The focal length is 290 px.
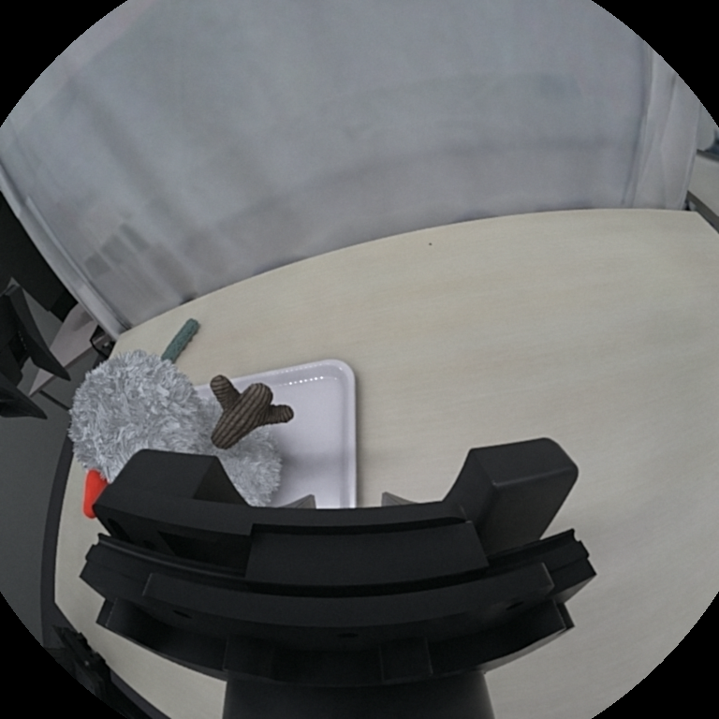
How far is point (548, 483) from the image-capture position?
0.040 metres

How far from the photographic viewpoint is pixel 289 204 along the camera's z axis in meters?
0.403

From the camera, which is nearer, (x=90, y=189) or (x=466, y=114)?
(x=466, y=114)

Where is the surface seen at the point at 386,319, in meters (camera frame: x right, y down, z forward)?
(0.030, -0.045, 0.328)

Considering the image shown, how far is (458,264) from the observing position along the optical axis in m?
0.343

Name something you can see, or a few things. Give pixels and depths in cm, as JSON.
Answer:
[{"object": "teal scarf", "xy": [168, 354], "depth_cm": 41.6}]

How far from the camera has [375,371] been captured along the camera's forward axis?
0.969 feet

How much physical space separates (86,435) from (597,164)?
689mm

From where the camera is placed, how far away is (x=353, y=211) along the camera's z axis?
422 mm

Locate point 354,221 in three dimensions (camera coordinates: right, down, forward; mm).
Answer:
(-8, -222, 439)

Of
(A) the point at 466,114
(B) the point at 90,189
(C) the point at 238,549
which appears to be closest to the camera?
(C) the point at 238,549

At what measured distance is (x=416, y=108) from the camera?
28.3cm

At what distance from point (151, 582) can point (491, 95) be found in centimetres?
48.3

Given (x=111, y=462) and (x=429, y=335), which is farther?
(x=429, y=335)

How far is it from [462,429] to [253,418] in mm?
168

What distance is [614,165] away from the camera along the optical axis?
11.26 inches

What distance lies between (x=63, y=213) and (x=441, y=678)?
77.3cm

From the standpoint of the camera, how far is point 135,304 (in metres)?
0.567
